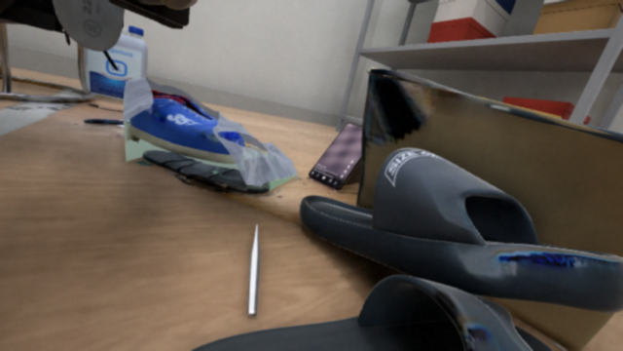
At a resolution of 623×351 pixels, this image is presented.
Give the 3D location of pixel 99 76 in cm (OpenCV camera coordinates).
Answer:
(-73.9, -34.5, 86.8)

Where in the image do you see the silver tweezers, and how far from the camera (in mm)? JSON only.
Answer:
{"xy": [256, 246], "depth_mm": 244}

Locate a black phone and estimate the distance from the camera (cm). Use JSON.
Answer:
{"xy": [343, 163], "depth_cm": 51.6}

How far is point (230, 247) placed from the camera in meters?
0.25

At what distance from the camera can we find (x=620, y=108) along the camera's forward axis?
3.126ft

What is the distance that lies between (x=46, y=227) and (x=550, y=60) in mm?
1524

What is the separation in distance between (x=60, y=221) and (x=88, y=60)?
915mm

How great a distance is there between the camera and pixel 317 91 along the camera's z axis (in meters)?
2.01

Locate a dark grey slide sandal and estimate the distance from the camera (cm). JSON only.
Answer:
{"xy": [431, 225], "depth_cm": 17.0}

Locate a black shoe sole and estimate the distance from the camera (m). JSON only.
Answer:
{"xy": [229, 183], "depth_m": 0.379}

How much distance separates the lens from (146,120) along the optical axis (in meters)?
0.46

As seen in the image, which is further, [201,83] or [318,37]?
[318,37]

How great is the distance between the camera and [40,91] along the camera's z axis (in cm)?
77.0

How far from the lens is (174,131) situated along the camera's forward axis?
0.45m

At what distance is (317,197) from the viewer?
1.176 feet

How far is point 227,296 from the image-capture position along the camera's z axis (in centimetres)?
18.9

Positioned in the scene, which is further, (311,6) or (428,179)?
(311,6)

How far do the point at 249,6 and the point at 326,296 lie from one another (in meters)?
1.82

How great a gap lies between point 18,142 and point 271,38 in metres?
1.59

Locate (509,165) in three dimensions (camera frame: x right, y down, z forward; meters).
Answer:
(0.167, -0.009, 0.210)

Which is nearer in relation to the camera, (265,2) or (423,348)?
(423,348)
